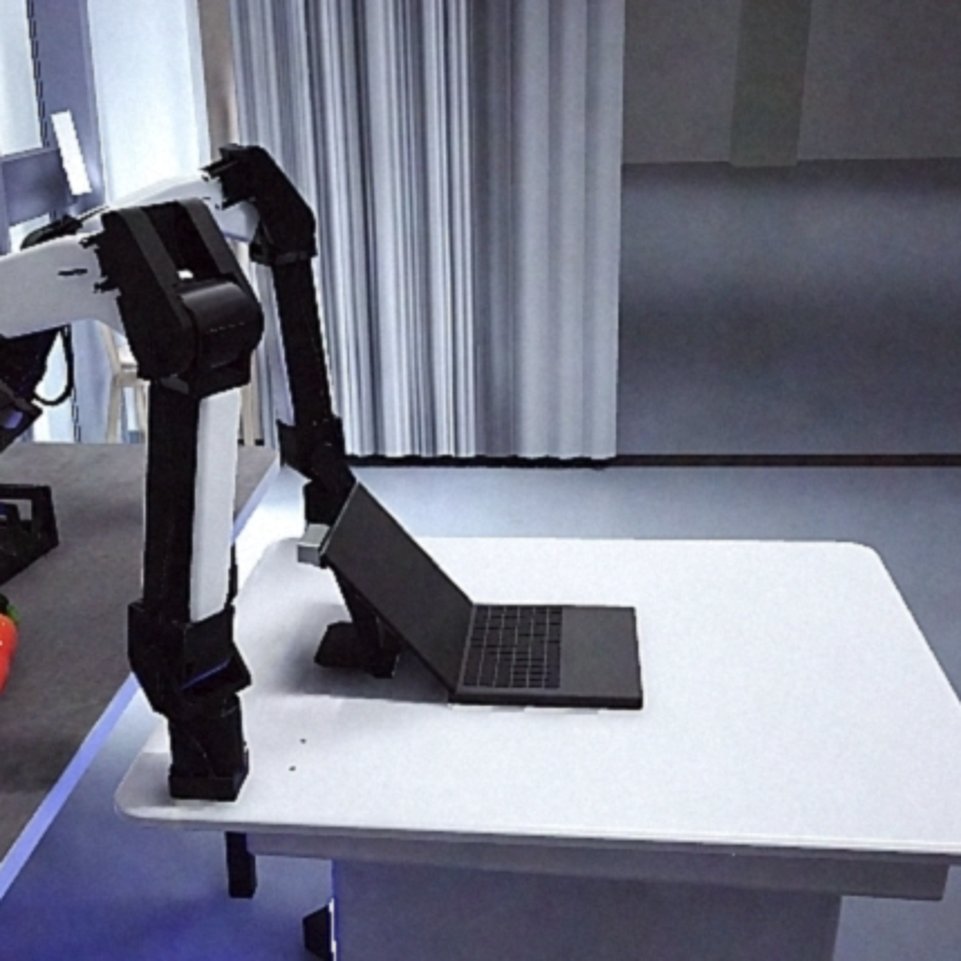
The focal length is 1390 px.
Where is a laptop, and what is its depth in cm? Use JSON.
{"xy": [467, 630], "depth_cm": 139.8}
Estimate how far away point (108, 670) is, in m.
1.373
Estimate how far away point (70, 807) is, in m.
2.624
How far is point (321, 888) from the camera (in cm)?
235.1
